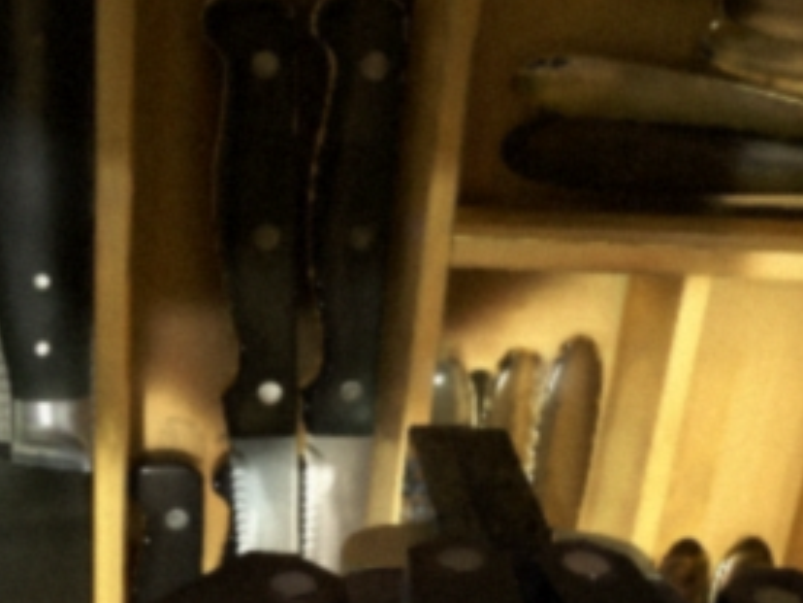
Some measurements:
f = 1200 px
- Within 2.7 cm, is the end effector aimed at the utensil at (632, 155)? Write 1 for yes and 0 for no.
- 0
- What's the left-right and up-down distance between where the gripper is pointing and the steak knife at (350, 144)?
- left by 0.6 cm, up by 2.6 cm
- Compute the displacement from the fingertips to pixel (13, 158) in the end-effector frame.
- left by 8.4 cm, up by 2.4 cm, forward by 12.5 cm
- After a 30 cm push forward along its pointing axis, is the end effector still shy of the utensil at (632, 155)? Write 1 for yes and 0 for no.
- 0
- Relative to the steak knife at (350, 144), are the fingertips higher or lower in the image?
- lower
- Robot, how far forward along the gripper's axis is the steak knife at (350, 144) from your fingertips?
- 12.7 cm
